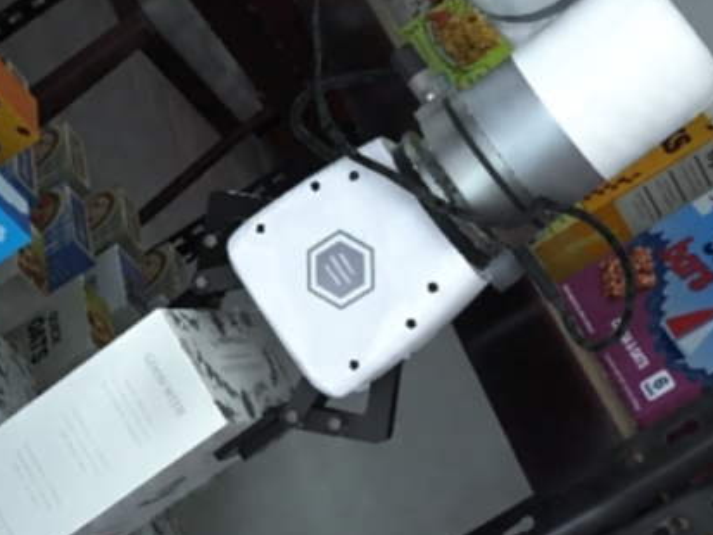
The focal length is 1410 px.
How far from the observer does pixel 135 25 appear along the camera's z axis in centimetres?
217.8

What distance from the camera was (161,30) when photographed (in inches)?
89.14

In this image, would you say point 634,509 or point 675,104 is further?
point 634,509

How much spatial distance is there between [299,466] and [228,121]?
92.6 centimetres

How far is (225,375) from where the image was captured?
27.55 inches

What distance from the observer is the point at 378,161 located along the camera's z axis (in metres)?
0.685

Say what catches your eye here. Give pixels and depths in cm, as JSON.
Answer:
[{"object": "white box", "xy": [95, 494], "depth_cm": 68.5}]

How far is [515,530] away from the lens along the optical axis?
4.835 ft

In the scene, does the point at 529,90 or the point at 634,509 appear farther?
the point at 634,509

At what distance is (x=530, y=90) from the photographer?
0.652 m

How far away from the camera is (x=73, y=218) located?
5.443 feet

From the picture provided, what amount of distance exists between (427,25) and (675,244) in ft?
1.336

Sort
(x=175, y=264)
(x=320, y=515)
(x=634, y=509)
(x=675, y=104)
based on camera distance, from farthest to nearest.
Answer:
(x=175, y=264) > (x=320, y=515) > (x=634, y=509) > (x=675, y=104)

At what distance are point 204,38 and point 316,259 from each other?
67.22 inches

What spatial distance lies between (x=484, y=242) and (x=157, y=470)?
0.190 m

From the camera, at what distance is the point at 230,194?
2.385 ft

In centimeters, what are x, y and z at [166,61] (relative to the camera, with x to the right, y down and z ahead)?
(-31.2, -33.8, 231.4)

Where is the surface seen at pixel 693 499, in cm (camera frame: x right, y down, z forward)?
(18.0, 12.4, 76.1)
